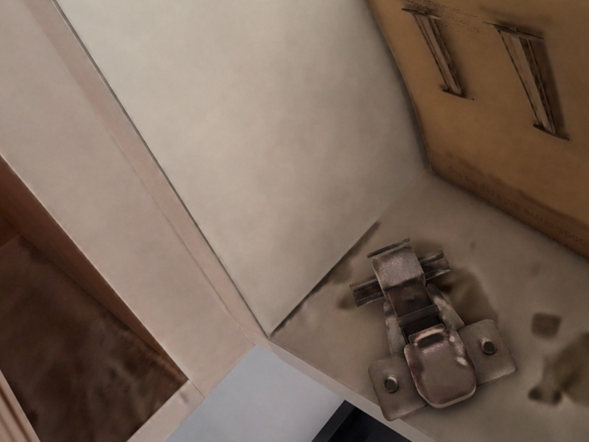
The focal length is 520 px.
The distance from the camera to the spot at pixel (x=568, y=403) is 0.196m.
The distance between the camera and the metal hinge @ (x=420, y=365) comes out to 0.214m.
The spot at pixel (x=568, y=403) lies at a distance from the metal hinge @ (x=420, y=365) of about 0.059m.
